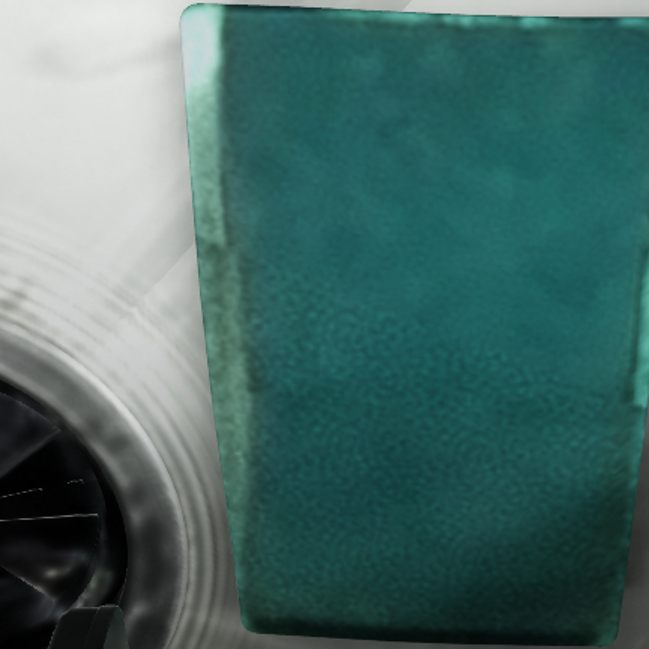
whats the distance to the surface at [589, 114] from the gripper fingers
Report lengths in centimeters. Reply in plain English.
The gap between the jaw tips and the surface at [589, 114] is about 7.3 centimetres.
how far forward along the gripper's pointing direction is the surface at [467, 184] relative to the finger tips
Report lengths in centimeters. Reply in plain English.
The forward distance from the fingertips along the gripper's pointing direction to the surface at [467, 184] is 5.0 centimetres.
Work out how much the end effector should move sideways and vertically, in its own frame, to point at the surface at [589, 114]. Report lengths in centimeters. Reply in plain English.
Aligning the claw with the surface at [589, 114] in gripper coordinates takes 1.9 centimetres right and 4.7 centimetres up.
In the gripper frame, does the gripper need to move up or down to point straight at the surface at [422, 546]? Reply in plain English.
For pointing at the surface at [422, 546], the required vertical shift in the end effector's frame is down.
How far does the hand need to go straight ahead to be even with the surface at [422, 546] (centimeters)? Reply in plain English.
The along-axis distance from the fingertips to the surface at [422, 546] works out to 4.0 centimetres.
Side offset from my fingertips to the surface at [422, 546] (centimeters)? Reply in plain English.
The left/right displacement of the surface at [422, 546] relative to the tool tip is 0.4 centimetres left.
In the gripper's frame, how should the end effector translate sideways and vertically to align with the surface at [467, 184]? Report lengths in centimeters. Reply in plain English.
To center the surface at [467, 184] on the tool axis, the gripper moves 0.1 centimetres right and 3.7 centimetres up.
